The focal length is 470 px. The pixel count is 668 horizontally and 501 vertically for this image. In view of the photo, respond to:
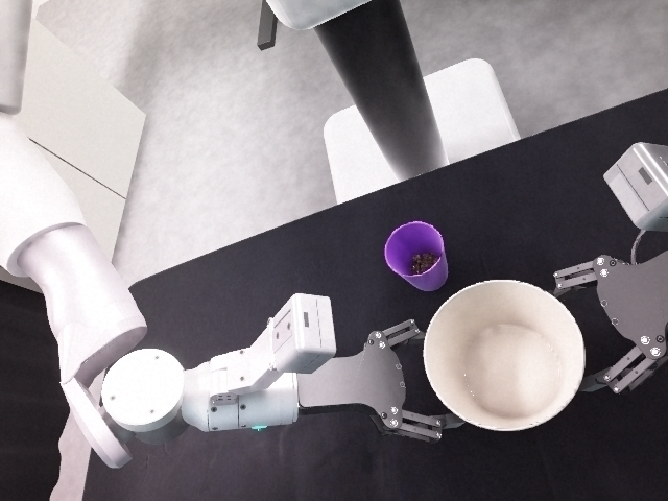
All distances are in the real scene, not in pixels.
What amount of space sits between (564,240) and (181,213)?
62.74 inches

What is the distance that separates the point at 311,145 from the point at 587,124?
1240mm

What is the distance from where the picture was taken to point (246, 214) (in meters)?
1.709

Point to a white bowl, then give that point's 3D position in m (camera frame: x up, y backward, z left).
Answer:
[488, 379], at (-0.125, -0.452, -0.150)

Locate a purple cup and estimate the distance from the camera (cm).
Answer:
[399,252], 53.5 cm

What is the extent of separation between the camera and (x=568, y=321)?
0.391 meters

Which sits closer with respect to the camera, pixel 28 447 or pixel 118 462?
pixel 118 462

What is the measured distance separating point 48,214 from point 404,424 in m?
0.357

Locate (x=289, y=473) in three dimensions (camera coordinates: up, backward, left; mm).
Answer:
(-258, -539, 51)

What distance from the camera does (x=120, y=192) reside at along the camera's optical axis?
75.89 inches

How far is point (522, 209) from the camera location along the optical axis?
0.552 metres

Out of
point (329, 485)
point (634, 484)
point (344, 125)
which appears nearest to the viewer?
point (634, 484)

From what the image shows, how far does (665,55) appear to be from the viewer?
131.4 centimetres

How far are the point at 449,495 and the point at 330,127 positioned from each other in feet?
3.395

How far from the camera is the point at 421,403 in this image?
51.2 centimetres

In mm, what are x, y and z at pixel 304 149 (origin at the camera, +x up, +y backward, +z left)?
(373, -1722, 110)

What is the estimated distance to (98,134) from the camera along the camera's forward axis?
73.46 inches

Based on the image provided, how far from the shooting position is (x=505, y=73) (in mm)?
1503

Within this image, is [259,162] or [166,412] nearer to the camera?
[166,412]
